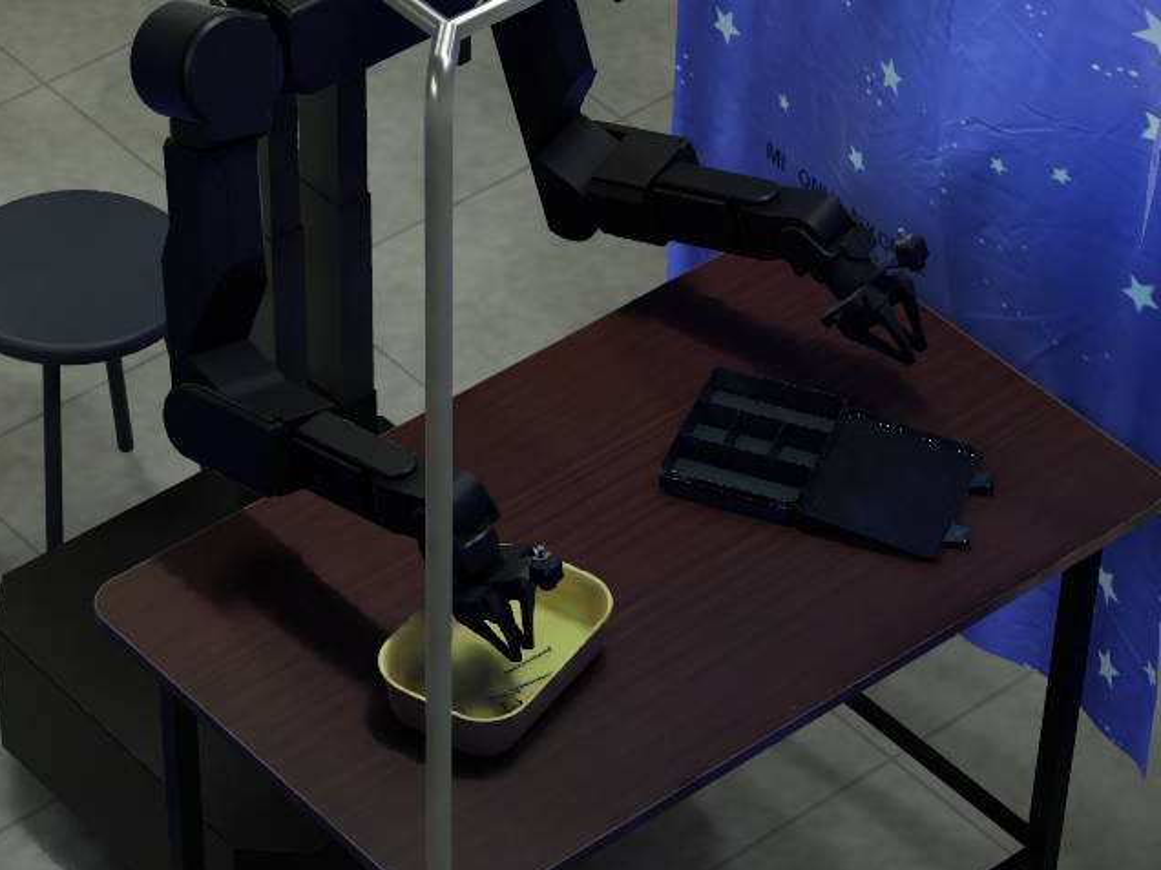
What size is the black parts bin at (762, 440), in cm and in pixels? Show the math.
Physical size: about 31.6 cm
Opposite edges: (681, 426), (963, 501)
Apparent size = sqrt((963 - 681)^2 + (501 - 426)^2) = 292 px
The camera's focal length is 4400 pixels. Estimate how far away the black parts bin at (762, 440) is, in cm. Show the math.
Depth = focal length * physical size / apparent size = 4400 * 31.6 / 292 = 476.2 cm
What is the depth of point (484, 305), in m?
6.099
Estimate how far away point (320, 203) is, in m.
4.868
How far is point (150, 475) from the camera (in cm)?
584.5
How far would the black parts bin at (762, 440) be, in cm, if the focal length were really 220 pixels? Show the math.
Depth = focal length * physical size / apparent size = 220 * 31.6 / 292 = 23.8 cm
